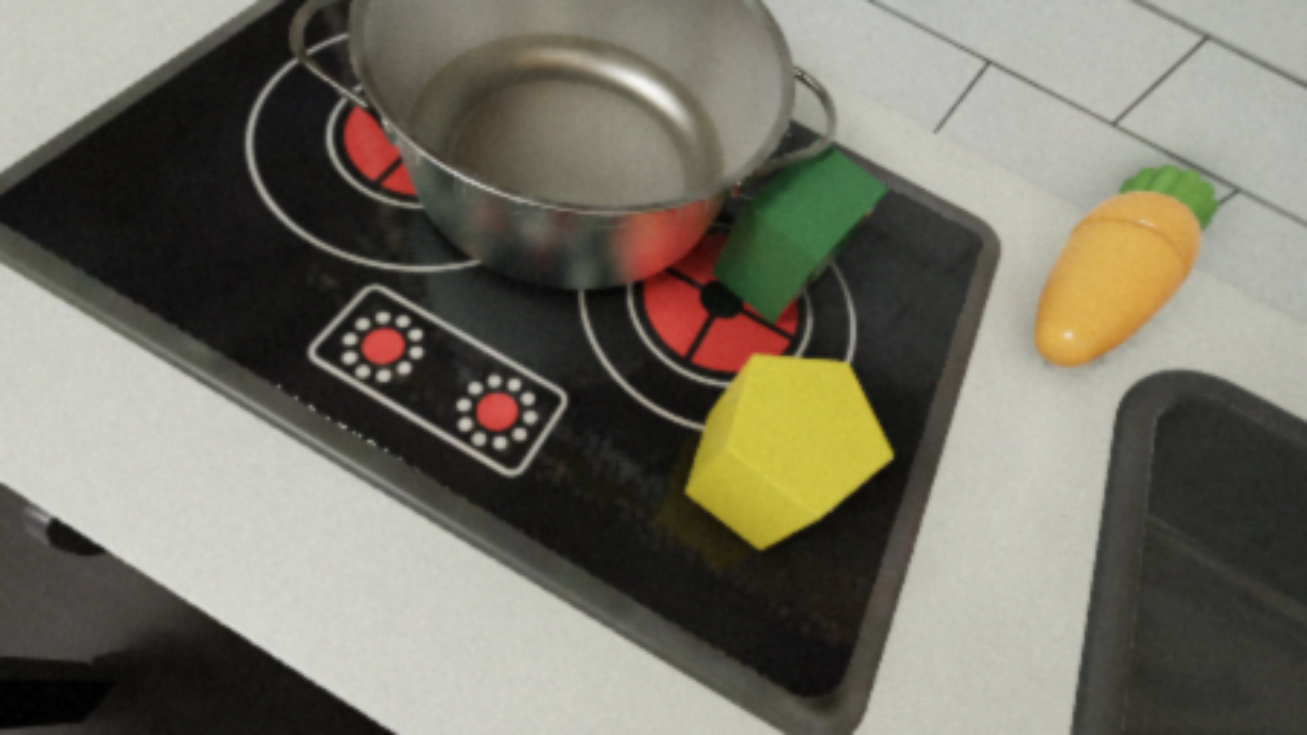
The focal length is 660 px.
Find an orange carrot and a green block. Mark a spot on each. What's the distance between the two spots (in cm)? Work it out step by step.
Orange carrot: at (1085, 279), depth ≈ 21.3 cm
Green block: at (770, 247), depth ≈ 18.9 cm
Offset in the image plane ≈ 10.6 cm
Depth offset = 21.3 - 18.9 = 2.4 cm
Total distance = √(offset in the image plane² + depth offset²) = √(10.6² + 2.4²) = 10.9 cm
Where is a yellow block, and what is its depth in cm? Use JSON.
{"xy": [808, 458], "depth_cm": 14.9}
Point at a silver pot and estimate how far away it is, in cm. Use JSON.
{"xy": [652, 76], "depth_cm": 24.3}
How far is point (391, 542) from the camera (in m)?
0.165
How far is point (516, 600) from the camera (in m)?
0.164
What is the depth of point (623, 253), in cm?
18.1
